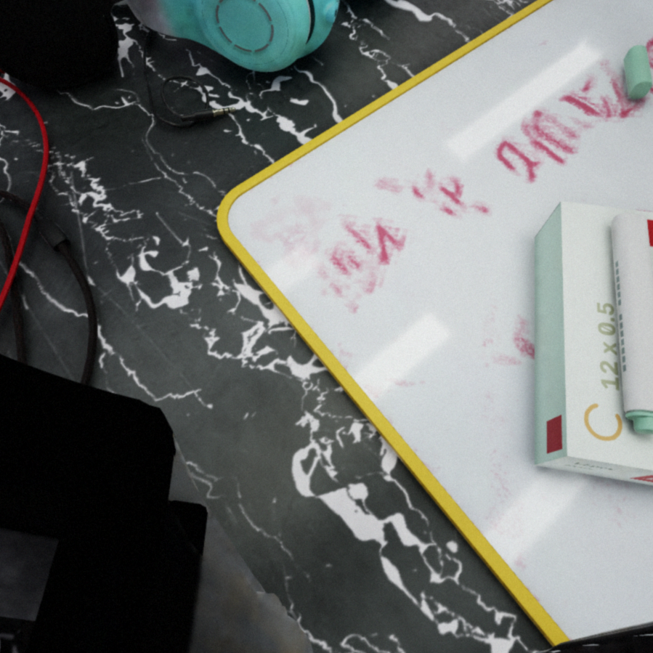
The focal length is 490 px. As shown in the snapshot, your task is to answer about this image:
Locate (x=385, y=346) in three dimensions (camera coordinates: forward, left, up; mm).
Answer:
(230, -28, -9)

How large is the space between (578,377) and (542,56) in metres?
0.22

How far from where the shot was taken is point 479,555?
0.20 metres

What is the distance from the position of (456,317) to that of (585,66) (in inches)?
7.55

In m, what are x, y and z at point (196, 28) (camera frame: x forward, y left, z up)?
(0.276, 0.076, 0.174)

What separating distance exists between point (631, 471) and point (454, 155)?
17.8cm

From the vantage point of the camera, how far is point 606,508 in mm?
204

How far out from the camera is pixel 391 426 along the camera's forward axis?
0.707 ft

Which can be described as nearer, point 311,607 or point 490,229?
point 311,607

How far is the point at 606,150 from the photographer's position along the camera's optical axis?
27.1 cm

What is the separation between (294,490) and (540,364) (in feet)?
0.40

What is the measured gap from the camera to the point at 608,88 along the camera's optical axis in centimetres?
28.8

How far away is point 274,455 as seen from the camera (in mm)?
217

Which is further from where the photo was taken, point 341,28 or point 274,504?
point 341,28

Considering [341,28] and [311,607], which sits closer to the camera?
[311,607]

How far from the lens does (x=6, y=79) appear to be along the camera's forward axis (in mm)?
304

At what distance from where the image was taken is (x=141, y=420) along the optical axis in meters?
0.02

